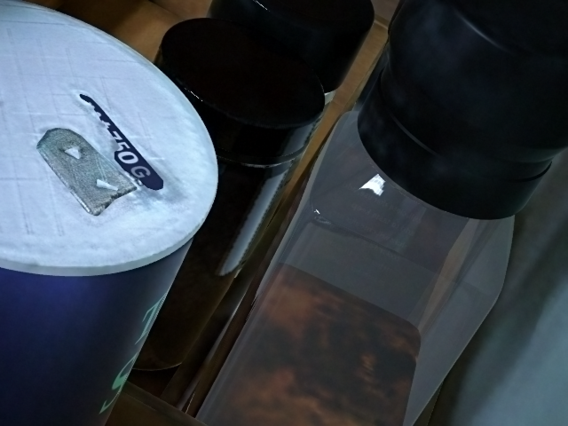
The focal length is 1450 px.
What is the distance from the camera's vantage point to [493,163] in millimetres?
335

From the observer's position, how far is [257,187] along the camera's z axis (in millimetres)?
411

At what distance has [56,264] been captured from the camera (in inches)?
10.46

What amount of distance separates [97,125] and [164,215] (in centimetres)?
2.7

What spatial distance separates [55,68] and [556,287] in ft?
0.490

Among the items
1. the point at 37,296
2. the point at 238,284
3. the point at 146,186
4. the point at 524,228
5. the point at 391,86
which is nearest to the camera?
the point at 37,296

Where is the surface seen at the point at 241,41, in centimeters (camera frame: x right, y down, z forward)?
(-1.2, -5.0, 42.1)

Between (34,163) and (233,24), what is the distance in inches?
6.05

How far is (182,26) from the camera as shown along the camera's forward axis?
1.360ft

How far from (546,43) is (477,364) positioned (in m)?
0.141

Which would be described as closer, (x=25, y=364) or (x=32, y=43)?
(x=25, y=364)

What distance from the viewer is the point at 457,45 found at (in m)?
0.321

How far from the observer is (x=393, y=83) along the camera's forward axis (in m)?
0.341

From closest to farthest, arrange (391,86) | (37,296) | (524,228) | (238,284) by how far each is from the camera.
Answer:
1. (37,296)
2. (391,86)
3. (238,284)
4. (524,228)

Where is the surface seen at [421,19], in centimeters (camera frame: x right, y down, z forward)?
(3.1, -4.4, 32.9)

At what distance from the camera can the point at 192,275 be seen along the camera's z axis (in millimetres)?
428

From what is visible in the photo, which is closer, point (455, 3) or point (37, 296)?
point (37, 296)

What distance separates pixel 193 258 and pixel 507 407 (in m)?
0.112

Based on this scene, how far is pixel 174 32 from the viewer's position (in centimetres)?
41.0

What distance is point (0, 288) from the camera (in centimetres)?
26.7

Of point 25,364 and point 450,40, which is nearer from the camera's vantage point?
point 25,364

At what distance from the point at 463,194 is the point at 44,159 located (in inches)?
4.11

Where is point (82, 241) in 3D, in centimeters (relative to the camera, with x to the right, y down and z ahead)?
(-3.8, 0.5, 27.2)
